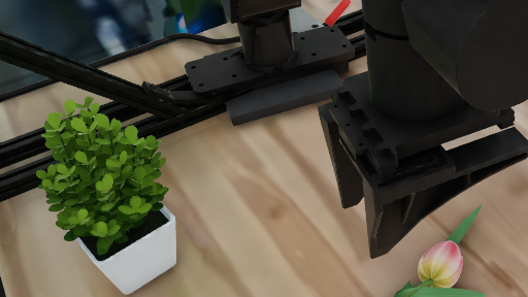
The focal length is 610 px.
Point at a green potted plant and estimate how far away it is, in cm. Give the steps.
Location: (126, 190)
Endpoints: (89, 96), (120, 291)
Size in pixels = √((120 − 89)² + (291 − 96)²) = 197 px
True size ≈ 16.9 cm
Depth = focal length × true size ÷ size in pixels = 610 × 16.9 ÷ 197 = 52.3 cm
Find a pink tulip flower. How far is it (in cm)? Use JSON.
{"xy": [449, 260], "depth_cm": 50.8}
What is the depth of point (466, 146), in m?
0.360
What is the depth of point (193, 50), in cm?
82.0
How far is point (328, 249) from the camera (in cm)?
56.7
